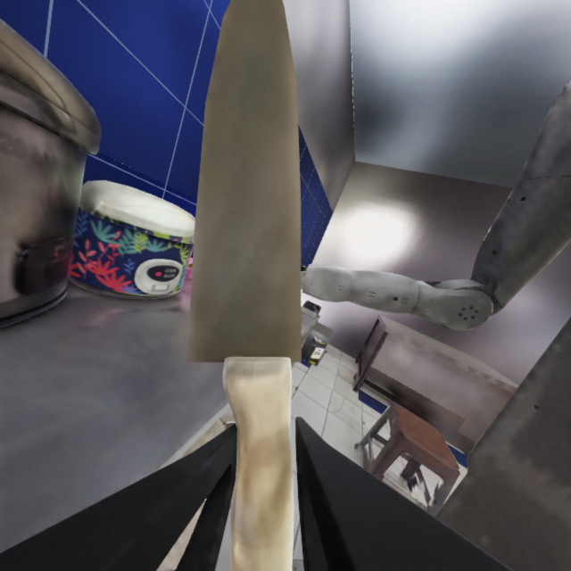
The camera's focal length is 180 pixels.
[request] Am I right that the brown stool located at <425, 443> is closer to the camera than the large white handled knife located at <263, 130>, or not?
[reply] no
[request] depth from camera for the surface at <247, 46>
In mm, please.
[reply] I'd estimate 103mm.
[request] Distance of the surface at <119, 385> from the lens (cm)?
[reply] I'd say 25.6cm.
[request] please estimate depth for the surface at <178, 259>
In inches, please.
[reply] Roughly 20.3in.
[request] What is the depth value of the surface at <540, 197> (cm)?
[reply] Looks like 33.2cm.
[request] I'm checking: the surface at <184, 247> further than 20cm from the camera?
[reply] yes
